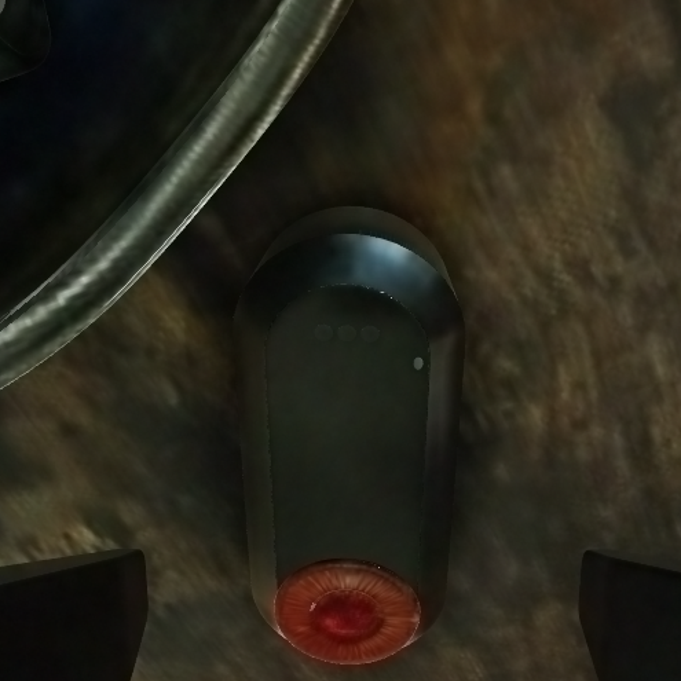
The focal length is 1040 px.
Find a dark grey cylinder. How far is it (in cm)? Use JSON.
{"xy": [372, 472], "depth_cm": 18.2}
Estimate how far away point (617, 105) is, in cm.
16.7
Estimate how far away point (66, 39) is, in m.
0.14
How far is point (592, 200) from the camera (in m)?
0.18
